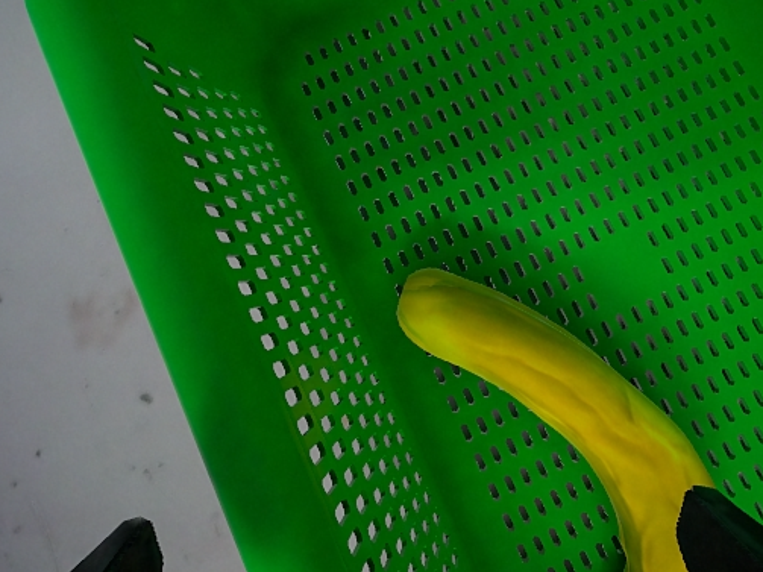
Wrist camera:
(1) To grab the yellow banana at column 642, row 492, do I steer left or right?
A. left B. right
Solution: B
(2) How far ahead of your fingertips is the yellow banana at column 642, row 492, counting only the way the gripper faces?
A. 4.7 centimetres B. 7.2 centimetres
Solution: A
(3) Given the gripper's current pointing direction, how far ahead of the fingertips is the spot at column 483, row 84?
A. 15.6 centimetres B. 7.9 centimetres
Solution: A
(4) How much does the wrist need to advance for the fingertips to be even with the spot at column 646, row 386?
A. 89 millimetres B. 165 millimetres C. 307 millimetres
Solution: A
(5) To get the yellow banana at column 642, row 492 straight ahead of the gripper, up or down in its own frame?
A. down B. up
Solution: A
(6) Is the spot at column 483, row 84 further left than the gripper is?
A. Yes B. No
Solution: B
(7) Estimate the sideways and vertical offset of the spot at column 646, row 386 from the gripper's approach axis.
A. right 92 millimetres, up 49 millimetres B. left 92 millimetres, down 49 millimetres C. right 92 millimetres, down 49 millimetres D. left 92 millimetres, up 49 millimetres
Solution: C
